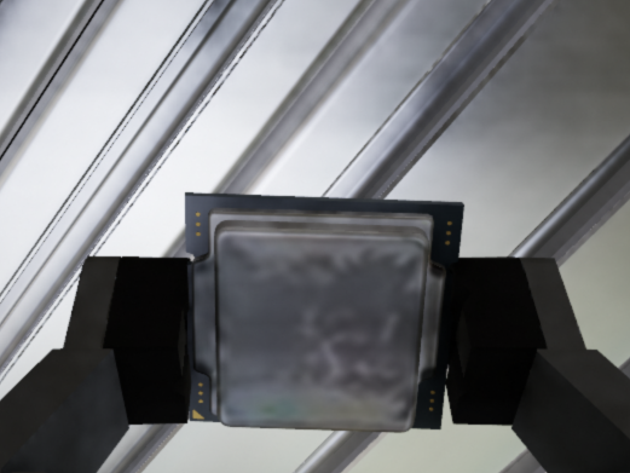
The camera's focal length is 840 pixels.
Input: Width of the silver cpu chip please. Give it in inches.
Output: 1.5
Input: How far does the camera sit from the silver cpu chip? Give it in inches.
Output: 4.4
